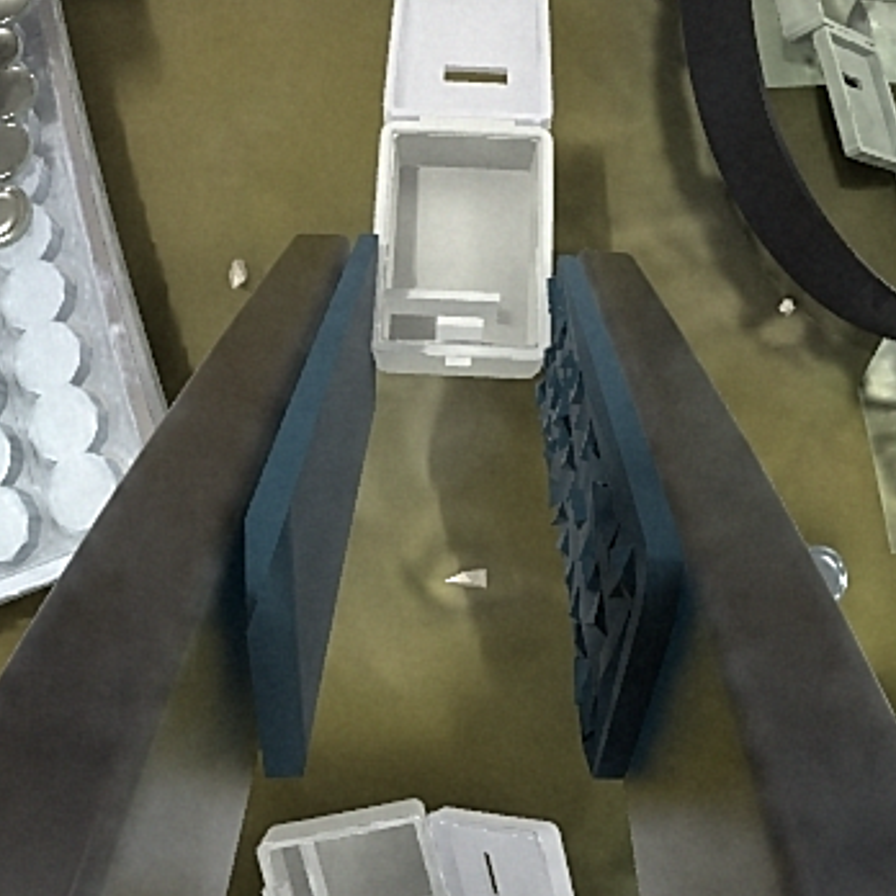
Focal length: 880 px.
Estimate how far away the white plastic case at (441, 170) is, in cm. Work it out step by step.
True size ~ 1.9 cm
Opposite edges: (378, 169), (553, 172)
Size in pixels = sqrt((553 - 378)**2 + (172 - 169)**2) = 175 px
Distance from the camera = focal length * true size / size in pixels = 880 * 1.9 / 175 = 9.6 cm
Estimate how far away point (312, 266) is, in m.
0.079
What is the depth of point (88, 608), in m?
0.037
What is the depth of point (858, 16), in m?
0.143
